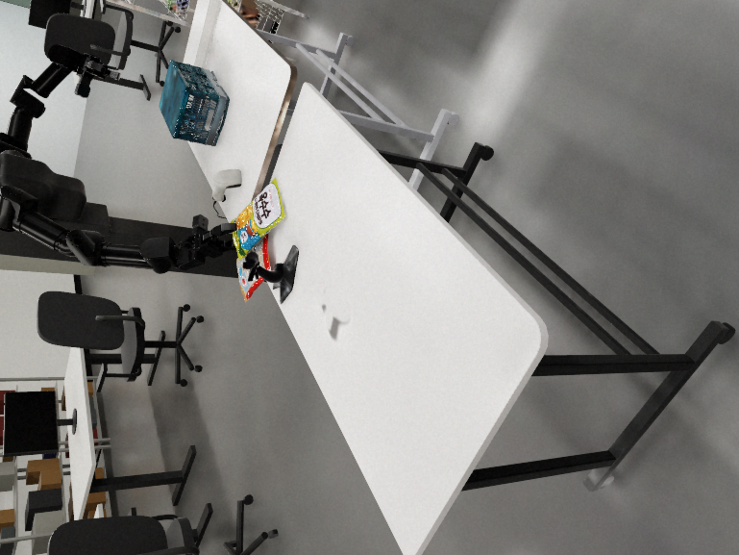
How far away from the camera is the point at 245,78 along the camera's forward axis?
6.831 feet

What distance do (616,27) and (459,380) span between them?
121.5 cm

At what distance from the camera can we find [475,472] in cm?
131.3

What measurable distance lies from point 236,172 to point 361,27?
1291mm

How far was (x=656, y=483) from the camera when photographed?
1.565 meters

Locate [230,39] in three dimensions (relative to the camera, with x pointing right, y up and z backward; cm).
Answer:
(-52.7, 89.7, -224.6)

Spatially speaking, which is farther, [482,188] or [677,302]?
[482,188]

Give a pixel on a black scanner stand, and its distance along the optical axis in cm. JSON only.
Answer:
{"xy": [284, 269], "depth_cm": 176.2}

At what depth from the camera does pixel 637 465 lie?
1.611 m

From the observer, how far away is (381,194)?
141.1cm

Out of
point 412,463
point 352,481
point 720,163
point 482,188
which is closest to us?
point 412,463

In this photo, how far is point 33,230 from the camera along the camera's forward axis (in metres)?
2.027

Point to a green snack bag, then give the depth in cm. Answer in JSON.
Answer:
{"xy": [253, 231], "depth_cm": 187.4}

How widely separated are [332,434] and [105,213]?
1429 millimetres

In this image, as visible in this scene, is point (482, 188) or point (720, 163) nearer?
point (720, 163)

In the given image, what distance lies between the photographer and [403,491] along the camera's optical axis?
1.269 meters

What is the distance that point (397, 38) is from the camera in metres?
2.650

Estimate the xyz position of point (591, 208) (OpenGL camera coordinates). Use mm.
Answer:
(647, 204, -1772)

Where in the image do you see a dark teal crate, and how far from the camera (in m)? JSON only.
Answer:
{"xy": [182, 87], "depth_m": 2.133}

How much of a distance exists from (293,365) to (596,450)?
1872 millimetres
